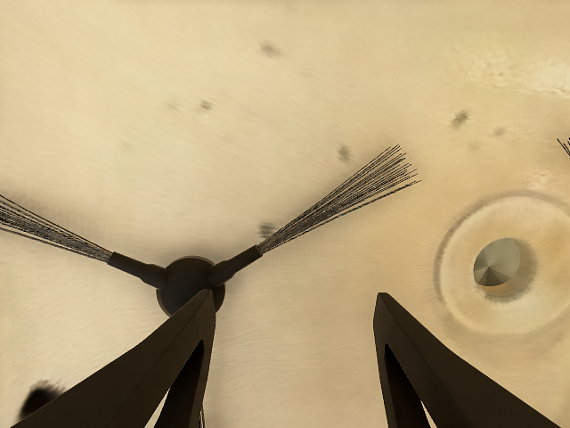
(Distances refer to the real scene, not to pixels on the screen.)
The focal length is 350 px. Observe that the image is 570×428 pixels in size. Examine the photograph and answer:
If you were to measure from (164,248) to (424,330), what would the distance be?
0.329 feet

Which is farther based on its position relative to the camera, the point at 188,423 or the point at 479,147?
the point at 479,147

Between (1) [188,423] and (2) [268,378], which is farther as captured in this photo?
(2) [268,378]

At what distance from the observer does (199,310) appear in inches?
3.76

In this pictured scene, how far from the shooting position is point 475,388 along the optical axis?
6.3 cm

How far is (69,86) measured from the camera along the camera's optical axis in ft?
0.400

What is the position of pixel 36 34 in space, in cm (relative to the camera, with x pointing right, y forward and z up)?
(-8.0, 11.5, 5.8)

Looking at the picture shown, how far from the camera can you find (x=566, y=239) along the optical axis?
0.484 ft

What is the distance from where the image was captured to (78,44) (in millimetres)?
120

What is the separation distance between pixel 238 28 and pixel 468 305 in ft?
0.473

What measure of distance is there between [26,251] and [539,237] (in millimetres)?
201

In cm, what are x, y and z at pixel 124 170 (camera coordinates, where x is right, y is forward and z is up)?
(-6.0, 13.3, 1.6)

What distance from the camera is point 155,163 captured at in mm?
134

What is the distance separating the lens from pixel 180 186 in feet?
0.448

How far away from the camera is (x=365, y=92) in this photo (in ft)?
0.418

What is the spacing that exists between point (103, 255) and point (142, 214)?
0.021m

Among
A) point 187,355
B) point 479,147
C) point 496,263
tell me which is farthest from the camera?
point 496,263
